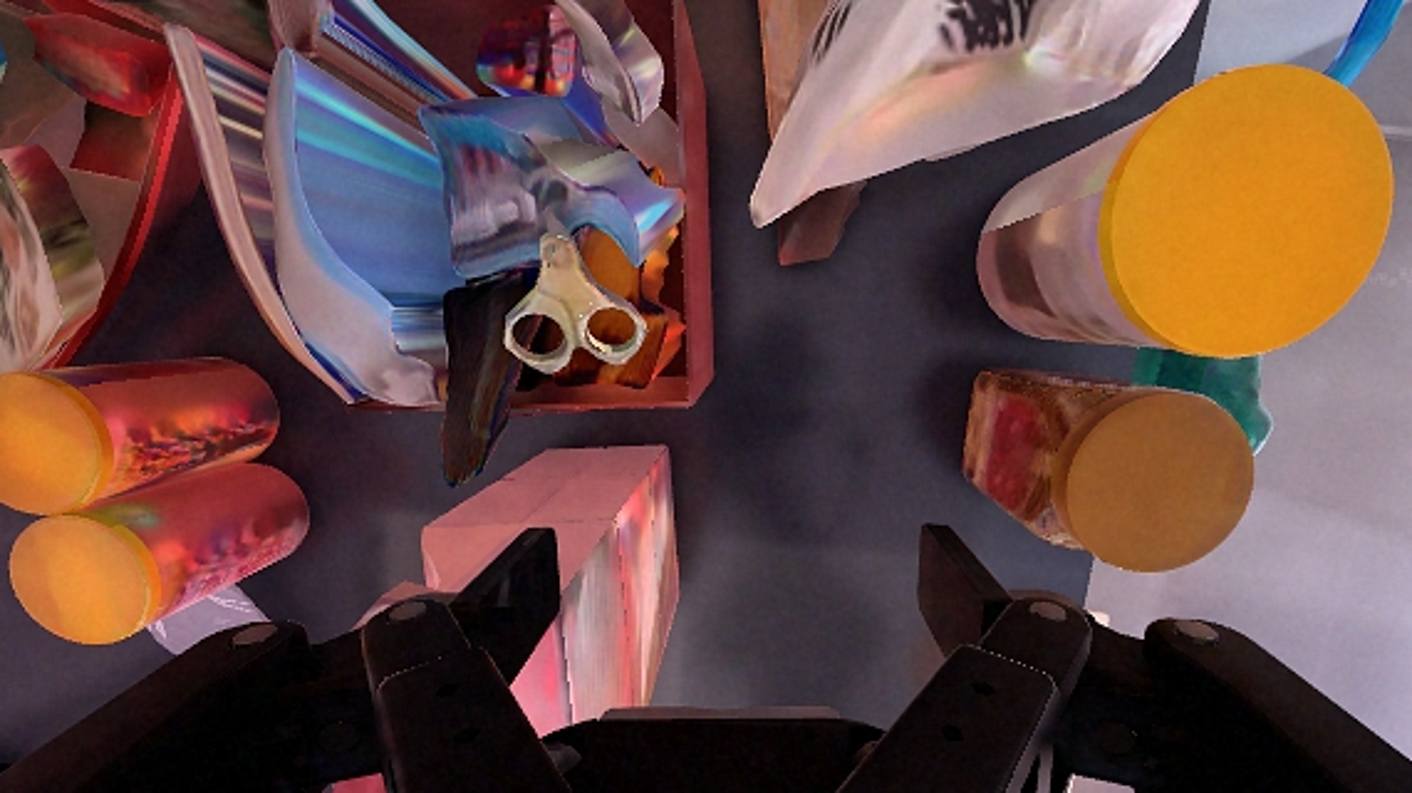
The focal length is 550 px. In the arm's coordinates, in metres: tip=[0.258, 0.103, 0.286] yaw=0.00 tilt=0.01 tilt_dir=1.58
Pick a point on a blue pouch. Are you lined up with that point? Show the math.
Blue pouch: pixel (486, 142)
Spot straight below the gripper: (750, 410)
Offset right in the picture ≈ -0.095 m
Offset up in the picture ≈ 0.122 m
Picture right, in the arm's axes = (cos(yaw), sin(yaw)) = (cos(0.00), sin(0.00)) = (1.000, 0.000)
Picture up, in the arm's axes = (-sin(yaw), cos(yaw)) = (0.000, 1.000)
Move = offset right * picture right + offset up * picture up = -0.095 * (1.000, 0.000) + 0.122 * (0.000, 1.000) = (-0.095, 0.122) m
Target = tip + move = (0.258, 0.103) + (-0.095, 0.122) = (0.163, 0.225) m
Distance to move = sqrt((-0.095)^2 + 0.122^2) = 0.155 m
Lined up (within 0.02 m)? 0.155 >= 0.02, so no
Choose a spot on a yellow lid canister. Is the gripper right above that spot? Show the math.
Yellow lid canister: pixel (1054, 244)
Spot straight below the gripper: (750, 410)
Offset right in the picture ≈ 0.134 m
Offset up in the picture ≈ 0.089 m
Picture right, in the arm's axes = (cos(yaw), sin(yaw)) = (cos(0.00), sin(0.00)) = (1.000, 0.000)
Picture up, in the arm's axes = (-sin(yaw), cos(yaw)) = (0.000, 1.000)
Move = offset right * picture right + offset up * picture up = 0.134 * (1.000, 0.000) + 0.089 * (0.000, 1.000) = (0.134, 0.089) m
Target = tip + move = (0.258, 0.103) + (0.134, 0.089) = (0.392, 0.192) m
Distance to move = sqrt(0.134^2 + 0.089^2) = 0.161 m
Lined up (within 0.02 m)? 0.161 >= 0.02, so no
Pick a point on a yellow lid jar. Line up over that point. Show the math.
Yellow lid jar: pixel (239, 516)
Spot straight below the gripper: (750, 410)
Offset right in the picture ≈ -0.285 m
Offset up in the picture ≈ -0.051 m
Picture right, in the arm's axes = (cos(yaw), sin(yaw)) = (cos(0.00), sin(0.00)) = (1.000, 0.000)
Picture up, in the arm's axes = (-sin(yaw), cos(yaw)) = (0.000, 1.000)
Move = offset right * picture right + offset up * picture up = -0.285 * (1.000, 0.000) + (-0.051) * (0.000, 1.000) = (-0.285, -0.051) m
Target = tip + move = (0.258, 0.103) + (-0.285, -0.051) = (-0.027, 0.052) m
Distance to move = sqrt((-0.285)^2 + (-0.051)^2) = 0.290 m
Already lined up (within 0.02 m)? 0.290 >= 0.02, so no
